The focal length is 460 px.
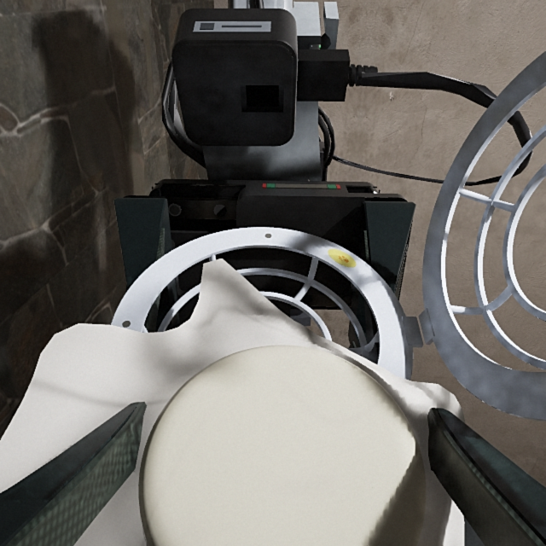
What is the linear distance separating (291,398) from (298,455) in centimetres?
1.2

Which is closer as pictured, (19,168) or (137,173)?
(19,168)

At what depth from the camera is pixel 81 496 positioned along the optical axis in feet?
0.221

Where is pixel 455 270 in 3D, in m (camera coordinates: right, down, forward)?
(0.547, -0.009, 1.373)

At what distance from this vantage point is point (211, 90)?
0.159m

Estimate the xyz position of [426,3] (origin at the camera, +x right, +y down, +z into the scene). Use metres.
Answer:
(0.350, -0.613, 1.041)

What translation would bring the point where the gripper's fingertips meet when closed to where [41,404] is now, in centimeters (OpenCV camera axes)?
(-5.3, -0.5, 0.3)

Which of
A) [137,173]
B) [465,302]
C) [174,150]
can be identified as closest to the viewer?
[137,173]

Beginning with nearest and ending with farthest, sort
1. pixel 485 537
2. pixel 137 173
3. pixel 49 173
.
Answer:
pixel 485 537 < pixel 49 173 < pixel 137 173

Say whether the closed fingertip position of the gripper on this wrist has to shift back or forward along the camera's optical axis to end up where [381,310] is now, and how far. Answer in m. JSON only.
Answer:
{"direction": "forward", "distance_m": 0.043}

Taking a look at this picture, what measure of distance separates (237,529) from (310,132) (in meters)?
0.163

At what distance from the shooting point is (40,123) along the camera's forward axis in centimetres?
55.2

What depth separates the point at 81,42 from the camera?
2.018 ft

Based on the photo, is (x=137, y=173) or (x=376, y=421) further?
(x=137, y=173)

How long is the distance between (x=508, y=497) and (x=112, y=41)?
78.1cm

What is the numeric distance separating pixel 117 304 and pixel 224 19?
2.289 ft

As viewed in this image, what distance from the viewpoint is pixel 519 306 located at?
139.8cm

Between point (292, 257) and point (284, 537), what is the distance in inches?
5.41

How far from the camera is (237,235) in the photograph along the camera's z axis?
0.532 ft

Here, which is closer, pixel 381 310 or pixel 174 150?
pixel 381 310

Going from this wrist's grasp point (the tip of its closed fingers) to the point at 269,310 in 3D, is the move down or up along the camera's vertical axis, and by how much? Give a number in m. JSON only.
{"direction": "up", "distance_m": 0.024}

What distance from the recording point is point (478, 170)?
1211mm

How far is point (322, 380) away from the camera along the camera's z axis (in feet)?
0.315

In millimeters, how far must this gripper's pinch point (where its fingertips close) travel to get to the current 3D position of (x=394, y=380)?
28

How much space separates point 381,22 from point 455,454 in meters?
1.197

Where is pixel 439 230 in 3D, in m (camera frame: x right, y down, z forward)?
(0.051, -0.013, 0.139)

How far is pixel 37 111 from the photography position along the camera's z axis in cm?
54.5
